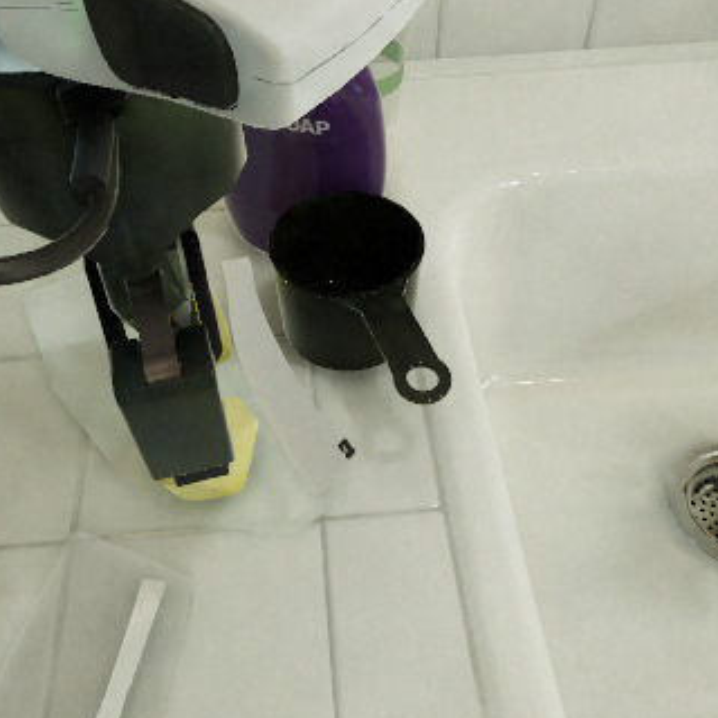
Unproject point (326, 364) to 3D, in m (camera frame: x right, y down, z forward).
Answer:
(-0.017, 0.003, 0.414)

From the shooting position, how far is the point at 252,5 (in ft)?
0.456

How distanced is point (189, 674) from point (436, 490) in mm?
133

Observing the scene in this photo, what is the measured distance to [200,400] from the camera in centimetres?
22.2

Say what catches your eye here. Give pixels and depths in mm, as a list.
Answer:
- black cup (375, 274): 454 mm
- clear plastic wrap (88, 631): 329 mm

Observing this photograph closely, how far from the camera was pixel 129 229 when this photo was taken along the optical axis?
0.212 meters

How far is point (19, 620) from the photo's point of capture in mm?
335

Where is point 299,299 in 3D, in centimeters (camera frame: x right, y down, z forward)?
(-2.9, -2.8, 38.3)

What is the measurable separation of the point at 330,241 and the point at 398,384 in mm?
126

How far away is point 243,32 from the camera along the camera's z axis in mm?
138

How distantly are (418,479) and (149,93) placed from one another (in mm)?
253

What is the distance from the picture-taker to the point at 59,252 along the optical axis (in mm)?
148

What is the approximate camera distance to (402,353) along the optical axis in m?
0.353

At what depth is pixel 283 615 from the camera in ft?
1.102
